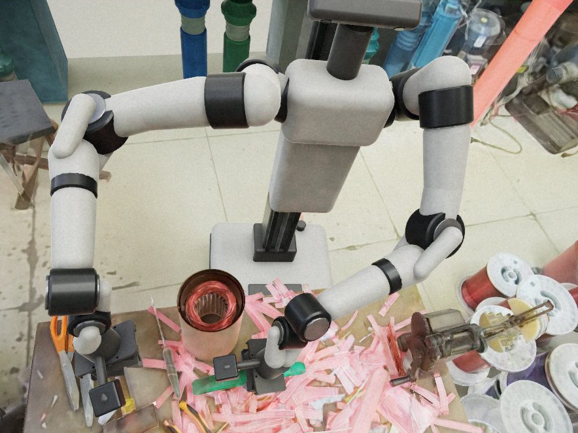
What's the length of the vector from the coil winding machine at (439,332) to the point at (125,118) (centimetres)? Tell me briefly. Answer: Approximately 73.0 centimetres.
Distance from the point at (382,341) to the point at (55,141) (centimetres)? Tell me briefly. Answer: 78.4 centimetres or so.
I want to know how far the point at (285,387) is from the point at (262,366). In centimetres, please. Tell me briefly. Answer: Estimated: 7.4 centimetres.
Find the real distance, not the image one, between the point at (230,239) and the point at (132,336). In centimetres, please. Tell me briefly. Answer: ~90.4 centimetres
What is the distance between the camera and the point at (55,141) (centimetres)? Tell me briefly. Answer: Around 58.0 centimetres.
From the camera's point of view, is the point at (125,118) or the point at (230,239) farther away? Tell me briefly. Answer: The point at (230,239) is the more distant one.
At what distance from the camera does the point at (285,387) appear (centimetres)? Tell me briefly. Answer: 75.2 centimetres.
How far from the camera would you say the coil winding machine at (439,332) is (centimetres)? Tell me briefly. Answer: Depth: 83.8 centimetres.
